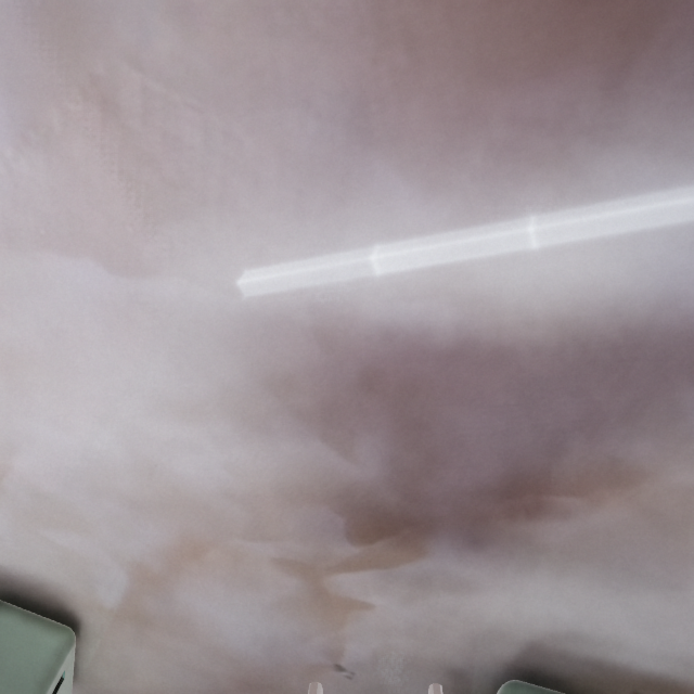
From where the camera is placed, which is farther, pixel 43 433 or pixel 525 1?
pixel 43 433

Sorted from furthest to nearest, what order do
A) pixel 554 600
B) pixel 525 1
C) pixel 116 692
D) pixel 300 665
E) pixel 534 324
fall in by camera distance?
pixel 116 692 > pixel 300 665 > pixel 554 600 > pixel 534 324 > pixel 525 1

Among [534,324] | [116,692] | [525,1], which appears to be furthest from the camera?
[116,692]

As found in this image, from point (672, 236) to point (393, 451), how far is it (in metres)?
0.048

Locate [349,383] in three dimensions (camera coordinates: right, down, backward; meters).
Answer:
(0.000, 0.005, -0.101)

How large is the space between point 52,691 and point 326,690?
0.059 meters

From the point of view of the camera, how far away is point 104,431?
0.122 m

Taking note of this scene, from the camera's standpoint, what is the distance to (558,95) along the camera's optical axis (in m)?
0.070

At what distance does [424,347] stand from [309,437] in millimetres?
26

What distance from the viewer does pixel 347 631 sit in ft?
0.472

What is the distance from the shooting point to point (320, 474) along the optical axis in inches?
4.54

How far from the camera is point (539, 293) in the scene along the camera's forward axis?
85 mm

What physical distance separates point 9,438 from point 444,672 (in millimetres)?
89

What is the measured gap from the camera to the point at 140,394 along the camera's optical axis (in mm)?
113

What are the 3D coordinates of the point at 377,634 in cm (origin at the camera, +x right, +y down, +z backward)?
(0.6, 5.3, -14.2)

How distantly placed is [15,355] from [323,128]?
64 millimetres

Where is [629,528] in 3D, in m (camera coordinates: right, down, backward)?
(0.039, 0.025, -0.106)

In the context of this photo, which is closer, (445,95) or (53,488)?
(445,95)

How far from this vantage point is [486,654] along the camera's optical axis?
0.449 ft

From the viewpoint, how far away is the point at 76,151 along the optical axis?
88 millimetres

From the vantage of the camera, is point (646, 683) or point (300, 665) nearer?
point (646, 683)

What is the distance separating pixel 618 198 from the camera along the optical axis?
7.5cm

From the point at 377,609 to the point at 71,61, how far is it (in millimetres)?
101
